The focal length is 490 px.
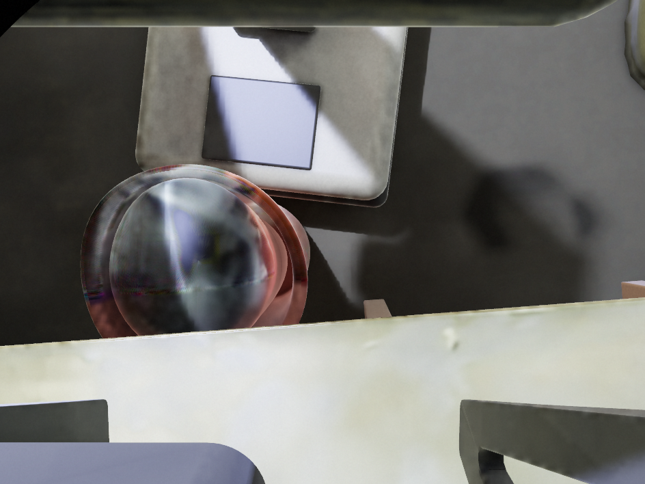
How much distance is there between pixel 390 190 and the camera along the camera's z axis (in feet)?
3.505

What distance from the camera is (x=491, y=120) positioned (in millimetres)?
1052

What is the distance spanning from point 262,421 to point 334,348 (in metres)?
0.055

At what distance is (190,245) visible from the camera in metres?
0.542

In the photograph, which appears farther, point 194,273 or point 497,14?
point 194,273

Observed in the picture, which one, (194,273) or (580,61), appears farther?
(580,61)

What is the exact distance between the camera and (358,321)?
25.7 centimetres

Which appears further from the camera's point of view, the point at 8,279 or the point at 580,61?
the point at 8,279

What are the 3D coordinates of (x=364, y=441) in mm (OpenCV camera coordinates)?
(22, 104, 258)

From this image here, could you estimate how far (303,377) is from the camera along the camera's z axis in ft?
0.852

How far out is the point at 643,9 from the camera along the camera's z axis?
36.82 inches

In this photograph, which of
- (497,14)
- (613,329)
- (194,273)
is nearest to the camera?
(497,14)

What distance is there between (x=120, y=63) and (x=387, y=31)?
2.017ft

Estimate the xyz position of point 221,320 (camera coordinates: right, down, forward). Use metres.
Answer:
(-0.116, 0.089, 0.561)

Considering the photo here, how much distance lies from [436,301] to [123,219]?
0.699 m

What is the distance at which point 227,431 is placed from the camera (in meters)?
0.263

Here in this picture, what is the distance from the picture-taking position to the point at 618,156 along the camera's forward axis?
103.8 centimetres

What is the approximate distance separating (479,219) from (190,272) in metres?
0.712

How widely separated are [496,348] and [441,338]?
0.093 feet

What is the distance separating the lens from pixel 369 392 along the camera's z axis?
10.15 inches

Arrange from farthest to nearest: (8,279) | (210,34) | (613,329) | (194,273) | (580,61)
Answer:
1. (8,279)
2. (580,61)
3. (210,34)
4. (194,273)
5. (613,329)

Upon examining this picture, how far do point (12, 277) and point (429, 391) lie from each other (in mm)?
1160

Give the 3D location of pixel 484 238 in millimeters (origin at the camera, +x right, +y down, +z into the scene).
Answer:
(347, -7, 1058)
